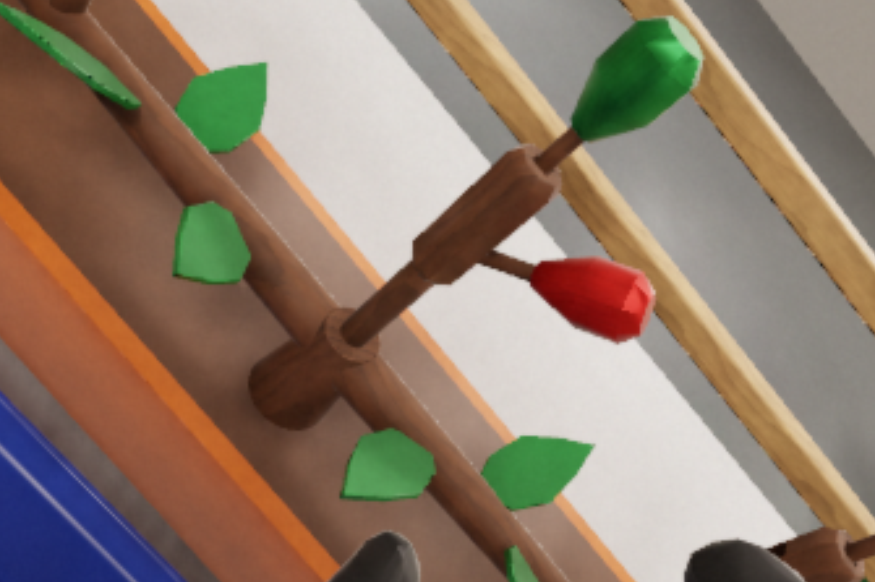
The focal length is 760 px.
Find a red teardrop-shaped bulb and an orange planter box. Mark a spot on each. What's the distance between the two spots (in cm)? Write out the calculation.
Red teardrop-shaped bulb: pixel (615, 298), depth ~ 15.2 cm
Orange planter box: pixel (95, 137), depth ~ 20.9 cm
Gap in the image plane ~ 14.6 cm
Depth gap = 20.9 - 15.2 = 5.7 cm
Distance = sqrt(gap in the image plane**2 + depth gap**2) = sqrt(14.6**2 + 5.7**2) = 15.7 cm
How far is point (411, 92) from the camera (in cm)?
41.1
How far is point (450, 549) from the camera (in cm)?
22.4
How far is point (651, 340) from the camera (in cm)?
196.0
